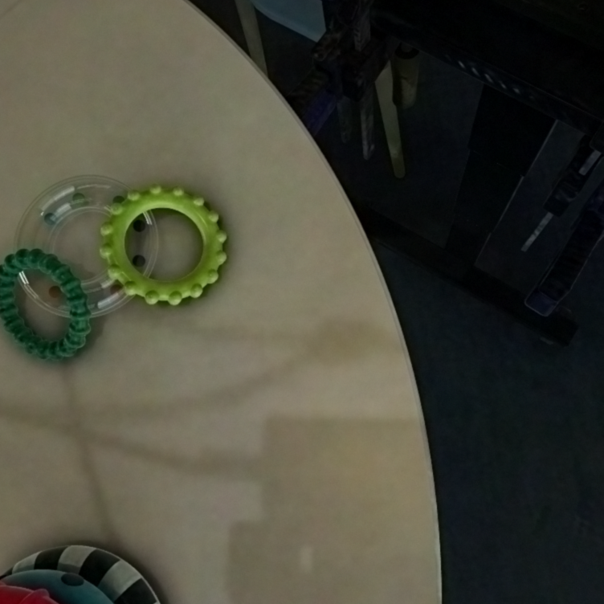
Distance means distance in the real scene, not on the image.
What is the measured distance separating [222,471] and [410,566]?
0.352 feet

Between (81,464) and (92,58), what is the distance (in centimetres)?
24.8

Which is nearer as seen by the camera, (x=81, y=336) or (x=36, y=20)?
(x=81, y=336)

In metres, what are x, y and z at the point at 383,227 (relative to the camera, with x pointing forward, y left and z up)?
(1.273, -0.171, 0.156)

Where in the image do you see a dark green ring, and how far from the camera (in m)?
(71, 286), 0.324 m

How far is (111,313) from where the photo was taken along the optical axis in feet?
1.161

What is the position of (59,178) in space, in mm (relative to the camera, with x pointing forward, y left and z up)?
(377, 147, 75)

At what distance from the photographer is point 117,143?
0.375 m

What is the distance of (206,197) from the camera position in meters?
0.359

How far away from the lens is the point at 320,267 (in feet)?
1.115

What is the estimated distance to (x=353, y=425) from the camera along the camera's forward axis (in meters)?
0.320

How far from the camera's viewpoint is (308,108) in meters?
0.473

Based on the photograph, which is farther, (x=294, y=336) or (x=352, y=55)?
(x=352, y=55)

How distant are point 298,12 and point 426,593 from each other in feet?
3.346

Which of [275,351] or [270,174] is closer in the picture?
[275,351]

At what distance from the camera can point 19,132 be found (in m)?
0.388

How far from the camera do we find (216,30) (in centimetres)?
38.1
